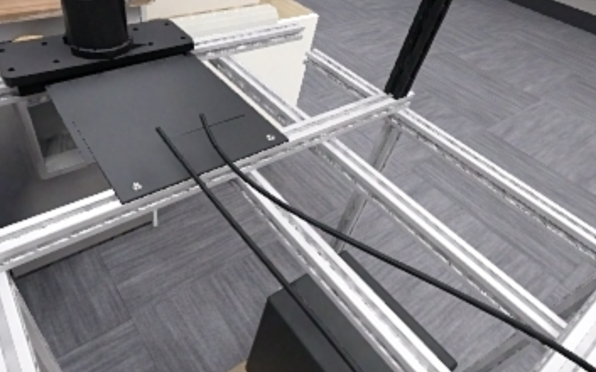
What's the depth of the surface at column 370, row 215 in this frame (mm)? Don't use digits. one thousand two hundred two millimetres
depth check: the surface at column 485, row 330 vs the surface at column 53, row 247, which is farther the surface at column 485, row 330
Check whether the surface at column 394, row 49 lies at a greater depth than the surface at column 515, row 237. yes
Find the distance between the surface at column 254, row 291 and the camera. Use mm. Don't use digits. nine hundred twenty-nine millimetres
Tell me the distance from the viewpoint to the surface at column 208, row 114. Use mm. Don't use digits. three hundred fifty-nine millimetres
